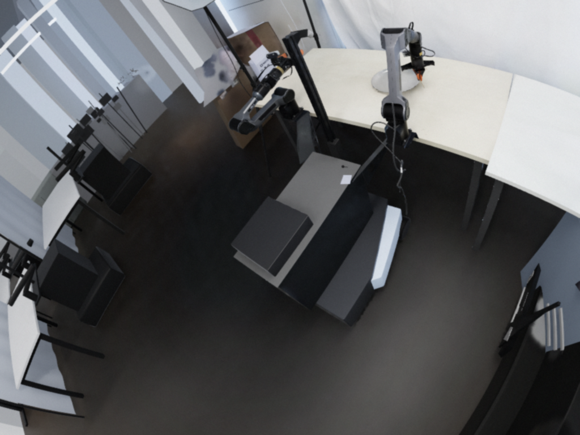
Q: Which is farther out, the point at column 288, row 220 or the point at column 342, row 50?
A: the point at column 342, row 50
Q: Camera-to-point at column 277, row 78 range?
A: 119.7 cm
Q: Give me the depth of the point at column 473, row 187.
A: 113.7 cm
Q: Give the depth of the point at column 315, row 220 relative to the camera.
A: 112.1 cm
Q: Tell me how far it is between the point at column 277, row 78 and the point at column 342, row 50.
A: 78.5 cm
